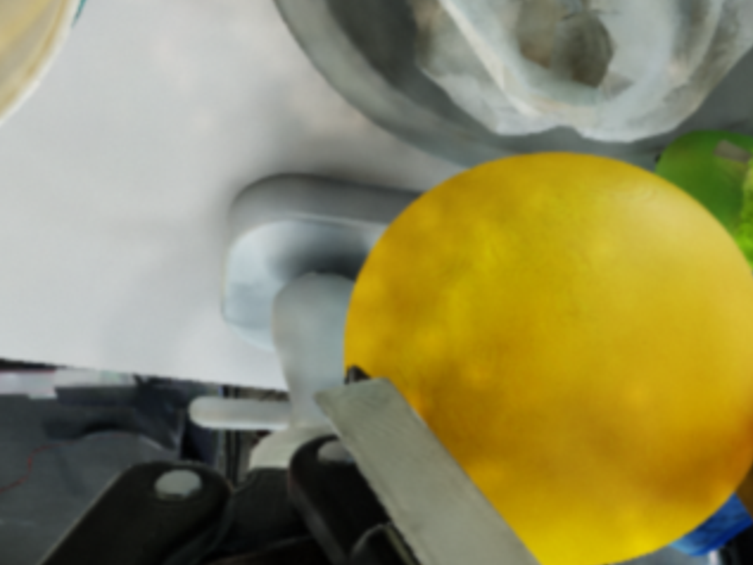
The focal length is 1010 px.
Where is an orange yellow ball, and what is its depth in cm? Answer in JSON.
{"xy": [571, 402], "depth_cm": 12.7}
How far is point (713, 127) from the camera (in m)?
0.262
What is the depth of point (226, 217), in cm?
28.5
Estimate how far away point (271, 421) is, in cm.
25.3
